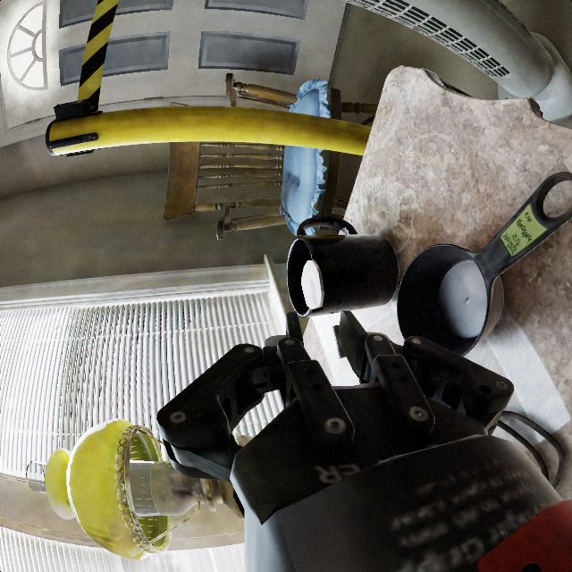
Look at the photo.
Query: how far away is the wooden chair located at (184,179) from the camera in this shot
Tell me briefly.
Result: Estimated at 106.7 cm.
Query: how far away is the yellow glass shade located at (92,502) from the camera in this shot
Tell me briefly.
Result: Estimated at 17.5 cm.
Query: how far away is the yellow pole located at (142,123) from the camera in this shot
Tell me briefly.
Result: Estimated at 34.2 cm.
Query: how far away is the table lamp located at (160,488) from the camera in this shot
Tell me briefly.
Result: Estimated at 25.2 cm.
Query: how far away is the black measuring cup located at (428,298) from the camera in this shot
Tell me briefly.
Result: Estimated at 21.8 cm.
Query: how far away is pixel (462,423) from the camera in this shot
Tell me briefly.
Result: Estimated at 7.1 cm.
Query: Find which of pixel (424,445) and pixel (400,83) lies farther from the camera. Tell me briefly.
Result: That's pixel (400,83).
